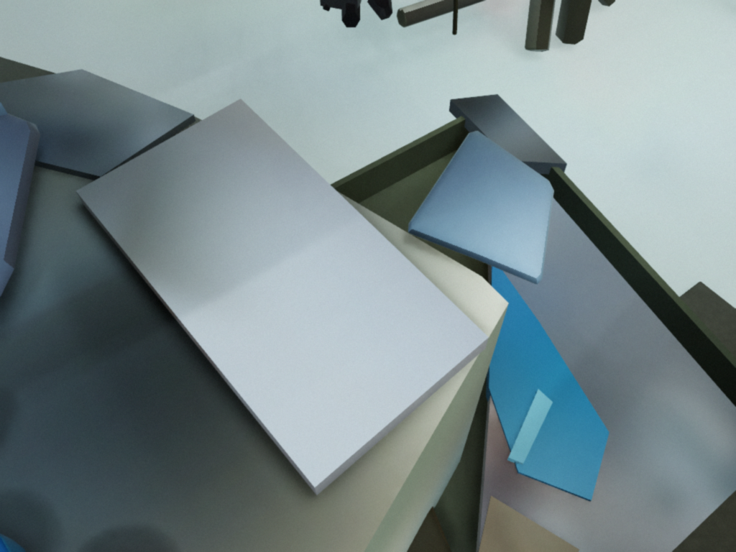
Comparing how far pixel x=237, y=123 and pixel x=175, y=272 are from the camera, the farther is pixel x=237, y=123.
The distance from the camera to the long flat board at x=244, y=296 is 8.9 inches.
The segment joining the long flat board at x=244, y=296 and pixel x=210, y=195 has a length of 2.1 inches.
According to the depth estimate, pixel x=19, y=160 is 10.1 inches from the camera.
